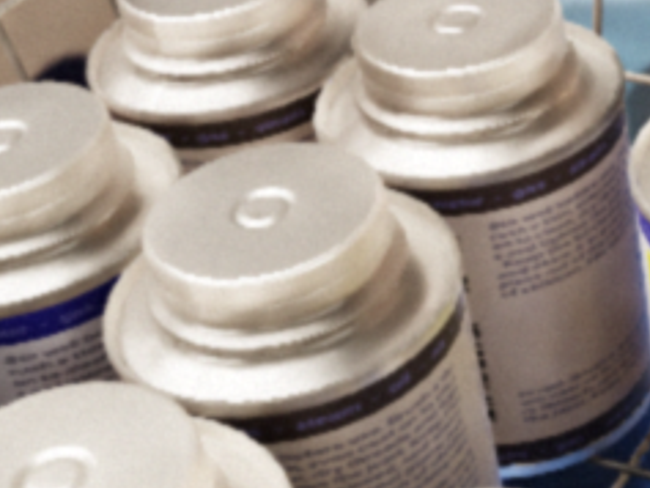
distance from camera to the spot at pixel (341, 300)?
31.0 centimeters.
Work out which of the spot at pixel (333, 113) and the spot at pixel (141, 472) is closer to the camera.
The spot at pixel (141, 472).
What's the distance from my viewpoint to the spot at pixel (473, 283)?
36.2 centimeters.
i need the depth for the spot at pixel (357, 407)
30.7 centimeters.
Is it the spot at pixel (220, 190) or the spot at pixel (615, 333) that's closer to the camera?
The spot at pixel (220, 190).
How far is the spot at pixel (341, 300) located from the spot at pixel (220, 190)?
3.4 centimeters.
